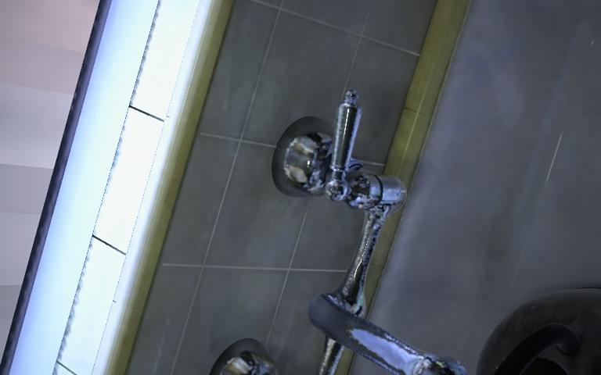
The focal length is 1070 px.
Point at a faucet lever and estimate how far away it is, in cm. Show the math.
Pixel: (331, 189)
Endpoints: (334, 201), (353, 89)
Size in the image = sqrt((353 - 334)**2 + (201 - 89)**2) = 114 px
Actual size ~ 8.7 cm
Distance from the camera = focal length * actual size / size in the image = 1070 * 8.7 / 114 = 81.7 cm
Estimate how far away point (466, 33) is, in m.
1.00
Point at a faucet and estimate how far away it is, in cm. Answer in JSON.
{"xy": [405, 358], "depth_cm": 74.8}
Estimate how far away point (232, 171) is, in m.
0.87
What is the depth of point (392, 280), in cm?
104.3
